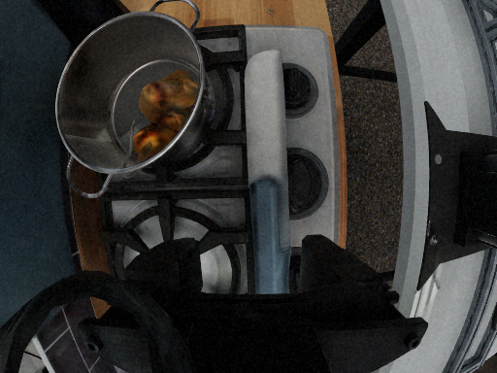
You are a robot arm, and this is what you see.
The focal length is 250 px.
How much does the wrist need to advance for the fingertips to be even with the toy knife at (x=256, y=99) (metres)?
About 0.063 m.
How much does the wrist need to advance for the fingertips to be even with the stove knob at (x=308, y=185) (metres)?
About 0.063 m.
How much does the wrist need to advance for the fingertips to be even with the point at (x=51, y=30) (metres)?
About 0.017 m.
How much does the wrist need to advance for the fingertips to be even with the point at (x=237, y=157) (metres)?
About 0.085 m.
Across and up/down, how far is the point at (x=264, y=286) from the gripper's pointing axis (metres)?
Right by 0.012 m and down by 0.047 m.
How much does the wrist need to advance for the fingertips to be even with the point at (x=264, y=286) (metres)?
About 0.064 m.
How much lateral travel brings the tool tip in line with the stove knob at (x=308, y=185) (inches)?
Right by 1.7 in.
